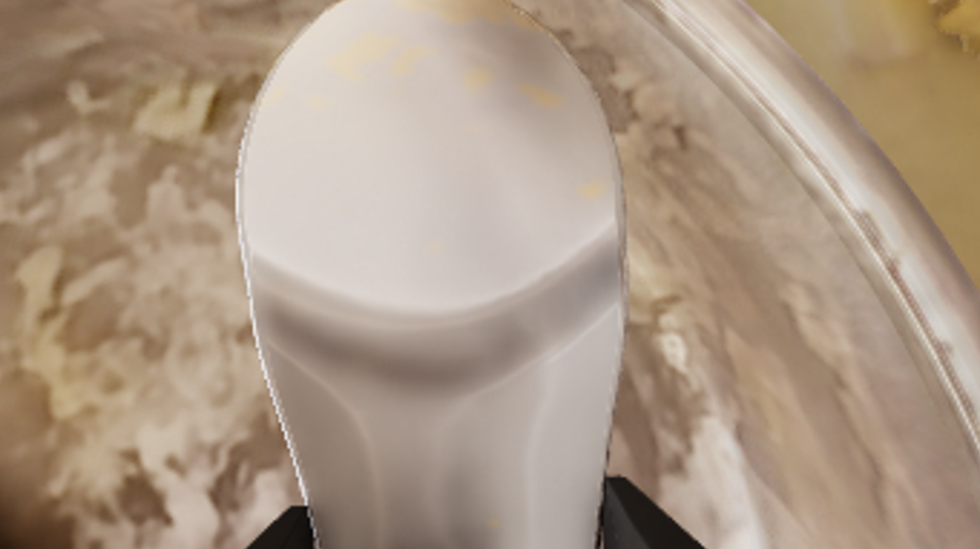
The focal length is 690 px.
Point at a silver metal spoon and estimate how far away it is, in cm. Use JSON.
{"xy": [377, 303], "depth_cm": 11.6}
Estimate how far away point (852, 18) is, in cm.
21.2
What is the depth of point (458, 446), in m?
0.112
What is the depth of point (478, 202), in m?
0.114
